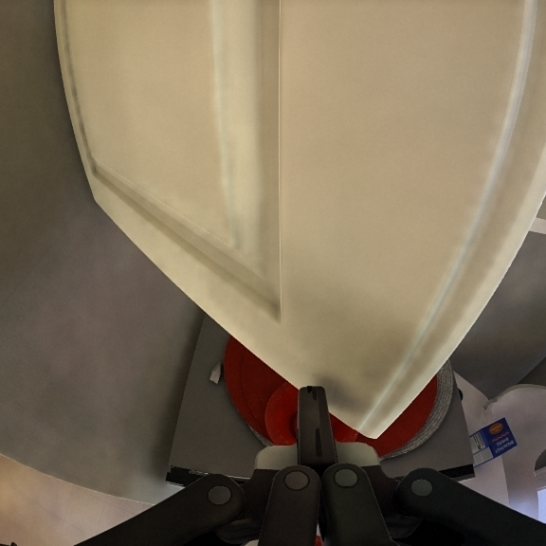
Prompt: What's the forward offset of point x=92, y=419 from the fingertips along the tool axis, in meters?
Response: 0.120 meters.

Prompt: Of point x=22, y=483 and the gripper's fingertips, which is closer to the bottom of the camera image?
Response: Point x=22, y=483 is nearer the bottom of the camera image than the gripper's fingertips.

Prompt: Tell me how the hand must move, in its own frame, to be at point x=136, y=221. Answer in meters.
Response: The gripper should go 0.108 meters to the left, 0.058 meters up and 0.085 meters forward.

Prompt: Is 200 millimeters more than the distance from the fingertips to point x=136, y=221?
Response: yes

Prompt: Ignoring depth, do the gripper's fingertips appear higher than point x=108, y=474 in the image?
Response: Yes.

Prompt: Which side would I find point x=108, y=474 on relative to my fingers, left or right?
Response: left

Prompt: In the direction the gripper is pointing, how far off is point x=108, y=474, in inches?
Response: 3.9 inches more.

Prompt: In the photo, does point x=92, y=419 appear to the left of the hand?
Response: yes

